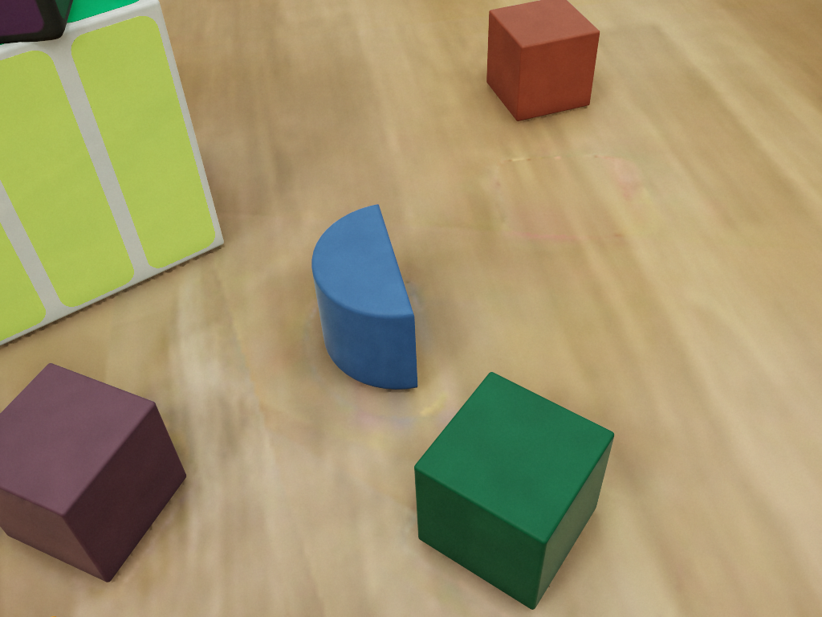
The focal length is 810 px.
Question: Which object lies further away from the lens, the small green cube at x=518, y=456 or the small red cube at x=539, y=60?
Answer: The small red cube, by depth.

Question: Which is closer to the camera if you compare the small blue block at x=380, y=349 and the small dark purple cube at x=100, y=452?
Answer: The small dark purple cube is in front.

Question: What's the real length of the small blue block at x=380, y=349, longest dimension (cm)?
Answer: I'd put the small blue block at x=380, y=349 at 4.0 centimeters.

